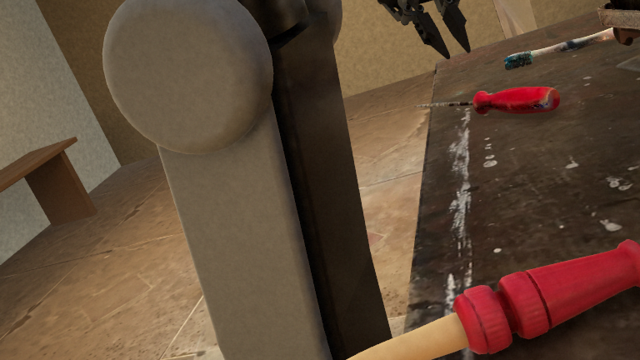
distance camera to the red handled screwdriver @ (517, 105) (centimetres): 61.0
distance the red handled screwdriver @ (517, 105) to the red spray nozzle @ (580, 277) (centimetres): 31.6
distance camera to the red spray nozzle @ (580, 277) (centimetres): 32.3
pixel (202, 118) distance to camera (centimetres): 52.8
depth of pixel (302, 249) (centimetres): 60.9
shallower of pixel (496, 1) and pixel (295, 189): pixel (295, 189)
